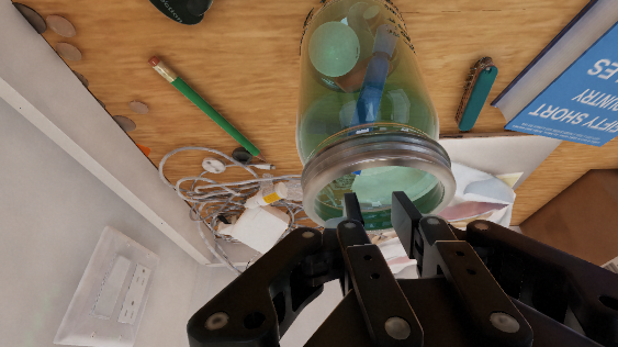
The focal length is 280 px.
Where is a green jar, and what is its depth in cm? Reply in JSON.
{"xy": [355, 84], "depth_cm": 15.1}
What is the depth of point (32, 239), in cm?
24.4
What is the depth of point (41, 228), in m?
0.252
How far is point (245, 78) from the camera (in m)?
0.287
